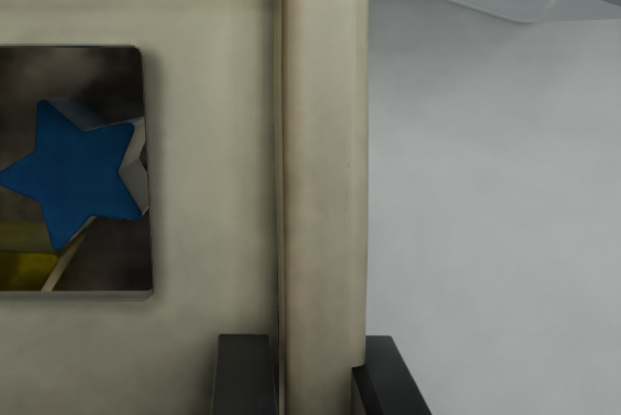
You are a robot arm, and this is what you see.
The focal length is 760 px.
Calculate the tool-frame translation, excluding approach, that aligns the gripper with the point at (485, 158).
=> 6.6 cm right and 2.2 cm up
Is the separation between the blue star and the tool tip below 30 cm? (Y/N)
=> Y
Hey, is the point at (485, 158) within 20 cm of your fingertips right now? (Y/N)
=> Y
